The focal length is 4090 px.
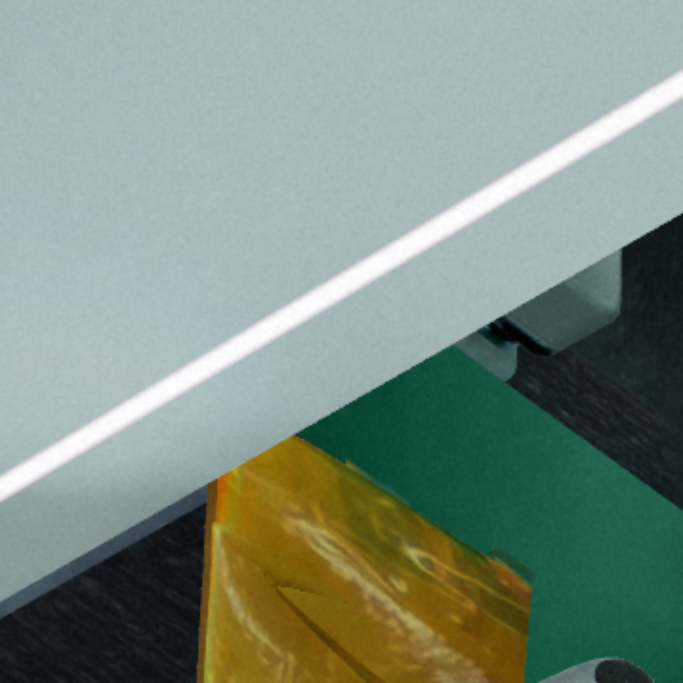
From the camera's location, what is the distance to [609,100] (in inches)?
130.55

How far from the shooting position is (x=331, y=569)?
12.225 feet

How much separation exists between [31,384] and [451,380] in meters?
0.613

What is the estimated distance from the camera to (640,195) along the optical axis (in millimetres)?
3398

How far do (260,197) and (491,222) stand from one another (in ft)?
0.638

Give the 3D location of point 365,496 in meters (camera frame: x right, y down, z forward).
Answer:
(0.022, 0.144, 3.796)

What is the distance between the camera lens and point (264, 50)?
329.6 cm

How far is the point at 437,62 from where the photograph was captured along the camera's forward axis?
329.5cm

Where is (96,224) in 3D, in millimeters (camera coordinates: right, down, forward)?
(-208, -99, 3463)

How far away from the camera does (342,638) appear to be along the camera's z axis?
146.51 inches

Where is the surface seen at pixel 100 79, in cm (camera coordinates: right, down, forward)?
(-19.6, -21.3, 333.2)

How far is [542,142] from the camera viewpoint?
335.7 cm

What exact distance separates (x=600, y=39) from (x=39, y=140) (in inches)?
18.83

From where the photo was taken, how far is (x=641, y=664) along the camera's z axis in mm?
4138

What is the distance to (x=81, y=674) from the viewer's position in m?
4.671
